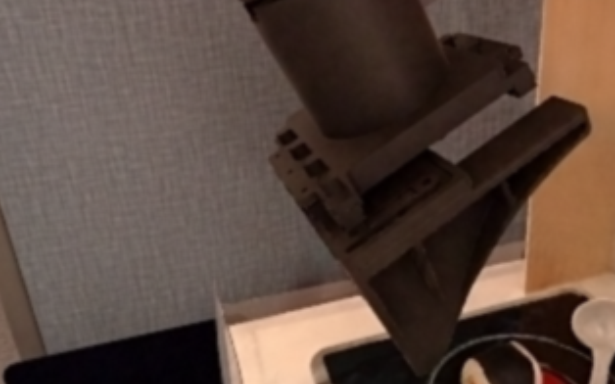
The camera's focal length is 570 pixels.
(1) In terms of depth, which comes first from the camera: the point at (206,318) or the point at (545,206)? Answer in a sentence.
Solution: The closer one is the point at (545,206).
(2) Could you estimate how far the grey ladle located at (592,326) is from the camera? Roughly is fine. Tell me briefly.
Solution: Roughly 34 cm from the viewpoint.
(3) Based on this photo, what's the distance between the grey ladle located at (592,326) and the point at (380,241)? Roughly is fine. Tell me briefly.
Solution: Looks like 23 cm.
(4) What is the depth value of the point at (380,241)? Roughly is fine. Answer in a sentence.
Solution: It's roughly 18 cm from the lens.
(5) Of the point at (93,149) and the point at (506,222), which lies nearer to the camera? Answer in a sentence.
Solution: Pretty sure it's the point at (506,222).
